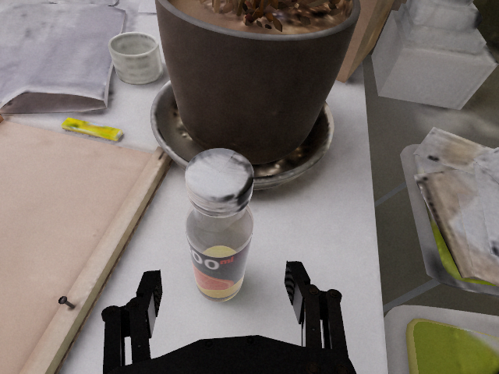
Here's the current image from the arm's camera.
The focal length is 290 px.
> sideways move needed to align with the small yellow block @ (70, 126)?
Best guess: 219 millimetres left.
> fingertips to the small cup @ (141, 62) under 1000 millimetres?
yes
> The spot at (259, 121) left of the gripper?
no
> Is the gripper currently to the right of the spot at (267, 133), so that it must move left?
no
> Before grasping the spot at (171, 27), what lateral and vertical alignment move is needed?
Move 40 millimetres left and 146 millimetres up to align with the spot at (171, 27).
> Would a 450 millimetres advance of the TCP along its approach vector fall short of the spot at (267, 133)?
no
